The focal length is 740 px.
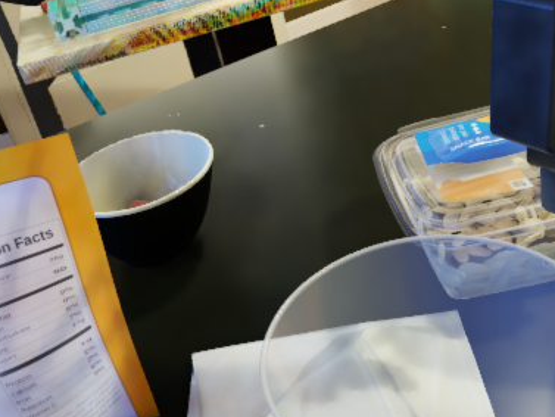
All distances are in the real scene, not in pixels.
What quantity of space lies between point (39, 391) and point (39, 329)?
0.108 ft

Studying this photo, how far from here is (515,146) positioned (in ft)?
1.454

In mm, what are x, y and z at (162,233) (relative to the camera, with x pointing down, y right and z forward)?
(18, -81, 520)

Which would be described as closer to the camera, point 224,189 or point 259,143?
point 224,189

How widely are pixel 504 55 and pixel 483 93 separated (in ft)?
1.406

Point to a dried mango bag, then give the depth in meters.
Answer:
[21,251], 0.332 meters

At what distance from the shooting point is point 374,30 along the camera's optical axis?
865 mm

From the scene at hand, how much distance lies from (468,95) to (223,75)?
0.291m

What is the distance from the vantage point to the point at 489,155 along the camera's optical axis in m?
0.443

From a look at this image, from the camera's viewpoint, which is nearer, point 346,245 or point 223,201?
point 346,245

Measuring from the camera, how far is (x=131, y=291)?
1.763ft

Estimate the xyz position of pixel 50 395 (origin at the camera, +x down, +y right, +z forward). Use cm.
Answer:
(9.2, -11.1, 35.9)

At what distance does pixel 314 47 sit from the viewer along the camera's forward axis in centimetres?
85.7

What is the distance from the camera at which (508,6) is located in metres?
0.259

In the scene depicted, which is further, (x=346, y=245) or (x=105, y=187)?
(x=105, y=187)

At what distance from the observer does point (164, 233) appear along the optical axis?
20.52 inches

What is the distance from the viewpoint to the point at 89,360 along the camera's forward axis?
368mm

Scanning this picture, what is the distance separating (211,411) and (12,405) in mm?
110
